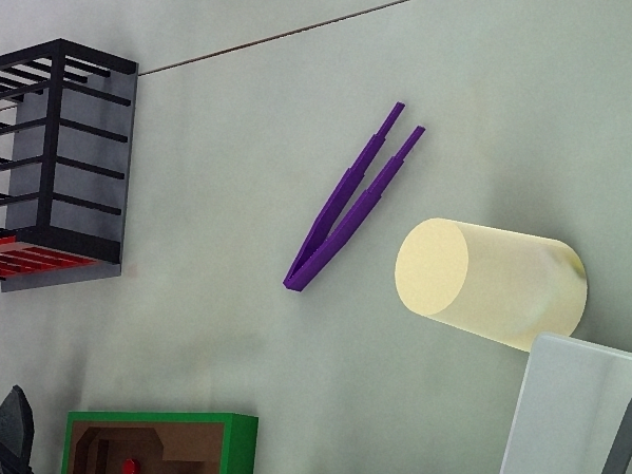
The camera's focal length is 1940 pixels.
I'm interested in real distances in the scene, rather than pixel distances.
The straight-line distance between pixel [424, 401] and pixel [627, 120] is 19.6 cm.
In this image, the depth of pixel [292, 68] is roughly 122.1 cm.
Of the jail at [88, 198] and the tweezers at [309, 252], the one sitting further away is the jail.
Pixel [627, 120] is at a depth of 102.0 cm.
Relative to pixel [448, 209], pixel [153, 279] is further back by 18.1 cm.
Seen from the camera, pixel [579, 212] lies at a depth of 103.1 cm.
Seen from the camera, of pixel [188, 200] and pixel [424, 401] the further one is pixel [188, 200].
